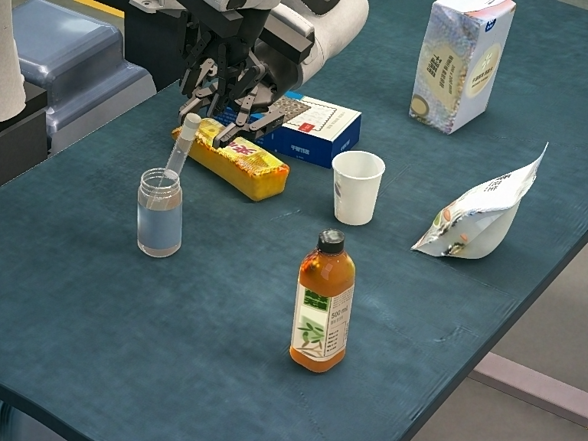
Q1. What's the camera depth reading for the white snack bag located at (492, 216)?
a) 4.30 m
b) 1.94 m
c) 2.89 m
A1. b

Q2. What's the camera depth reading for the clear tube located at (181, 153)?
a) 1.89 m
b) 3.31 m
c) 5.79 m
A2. a

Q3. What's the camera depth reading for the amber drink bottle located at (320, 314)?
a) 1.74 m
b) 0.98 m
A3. a

